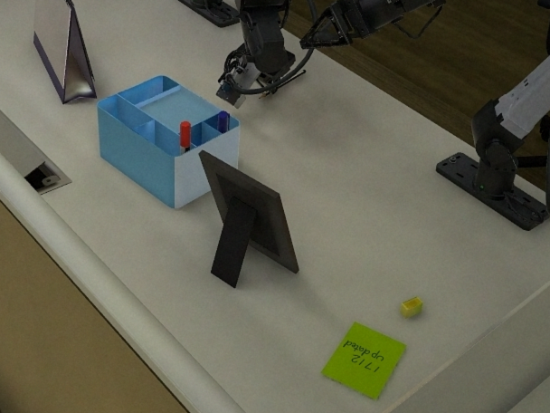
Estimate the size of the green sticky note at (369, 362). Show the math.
True size ≈ 7.8 cm
Endpoints: (338, 345), (390, 374)
Apparent size = sqrt((390 - 338)^2 + (374 - 345)^2) = 60 px
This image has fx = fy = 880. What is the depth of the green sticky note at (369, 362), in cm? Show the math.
Distance from the camera = focal length * true size / apparent size = 880 * 7.8 / 60 = 114.4 cm
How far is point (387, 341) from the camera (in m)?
1.172
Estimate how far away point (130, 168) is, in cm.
139.8
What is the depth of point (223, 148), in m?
1.386
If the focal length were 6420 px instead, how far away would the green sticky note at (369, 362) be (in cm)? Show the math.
Distance from the camera = focal length * true size / apparent size = 6420 * 7.8 / 60 = 834.6 cm
